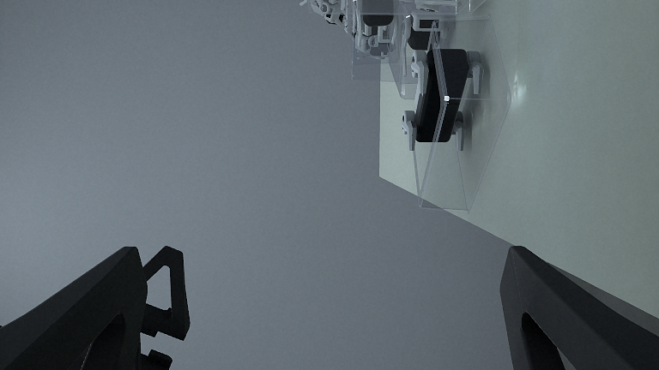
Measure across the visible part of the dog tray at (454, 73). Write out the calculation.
Physical size ≈ 18.7 cm
Opposite edges: (440, 210), (472, 16)
Apparent size = √((472 − 440)² + (210 − 16)²) = 197 px
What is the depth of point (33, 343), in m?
0.084
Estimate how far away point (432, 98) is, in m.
0.531
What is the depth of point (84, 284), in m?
0.104
